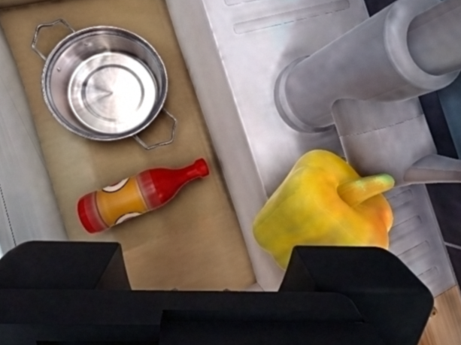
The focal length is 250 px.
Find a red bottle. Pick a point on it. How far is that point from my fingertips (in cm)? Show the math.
Where the fingertips would meet: pixel (200, 295), depth ≈ 14.2 cm
Red bottle: pixel (143, 188), depth ≈ 19.7 cm
Forward = object depth − fingertip depth = 19.7 − 14.2 = 5.5 cm
Right of the fingertips ≈ -4.7 cm
Down from the fingertips ≈ -5.0 cm
Distance = √(forward² + right² + down²) = √(5.5² + (-4.7)² + (-5.0)²) = 8.8 cm
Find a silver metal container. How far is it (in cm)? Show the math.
Location: (98, 63)
Opposite edges: (93, 139), (114, 27)
Size in the image = √((114 − 93)² + (139 − 27)²) = 114 px
Physical size ≈ 9.8 cm
Depth = focal length × physical size / size in the image = 250 × 9.8 / 114 = 21.5 cm
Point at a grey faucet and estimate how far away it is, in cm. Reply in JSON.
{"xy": [380, 148], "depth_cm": 10.7}
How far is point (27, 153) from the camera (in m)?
0.193
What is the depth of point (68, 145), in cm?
22.1
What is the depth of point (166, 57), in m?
0.249
